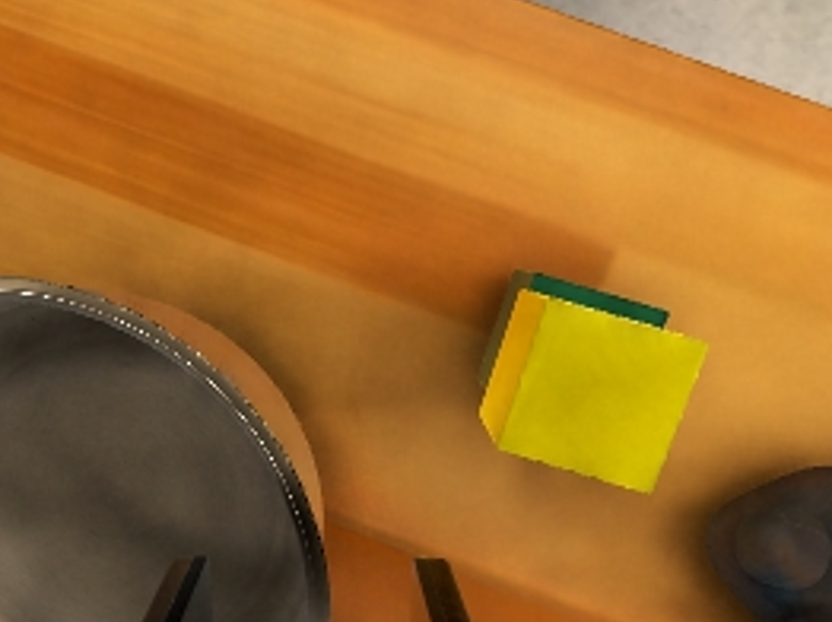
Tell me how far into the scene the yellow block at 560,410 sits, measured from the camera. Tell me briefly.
It's roughly 136 mm from the lens.
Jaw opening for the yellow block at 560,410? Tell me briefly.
Approximately 35 mm.
